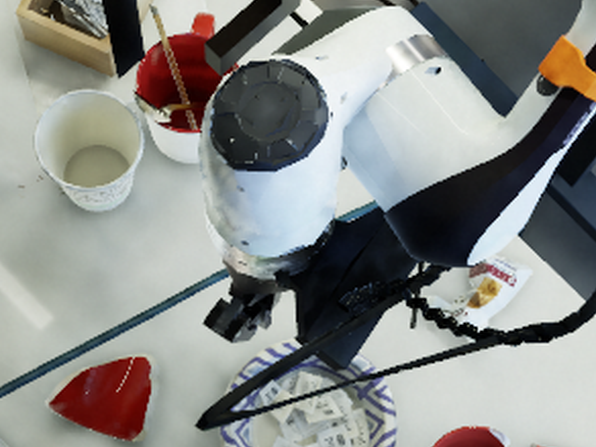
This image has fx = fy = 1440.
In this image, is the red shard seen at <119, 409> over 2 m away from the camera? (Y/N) N.
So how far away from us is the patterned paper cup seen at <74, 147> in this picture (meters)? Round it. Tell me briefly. The patterned paper cup seen at <74, 147> sits 1.3 m from the camera.
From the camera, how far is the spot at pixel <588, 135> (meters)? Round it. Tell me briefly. From where the picture was taken, the spot at pixel <588, 135> is about 1.9 m away.
